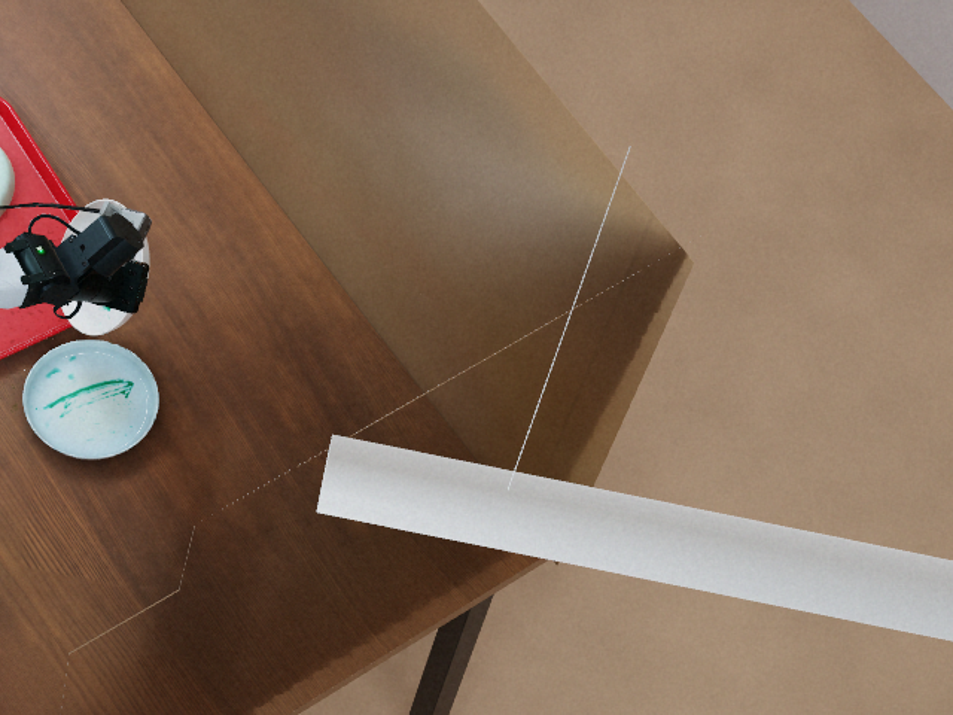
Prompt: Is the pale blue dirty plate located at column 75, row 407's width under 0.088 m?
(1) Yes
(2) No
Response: (2)

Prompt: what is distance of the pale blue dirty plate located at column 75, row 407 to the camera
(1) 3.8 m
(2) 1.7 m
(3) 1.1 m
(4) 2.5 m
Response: (1)

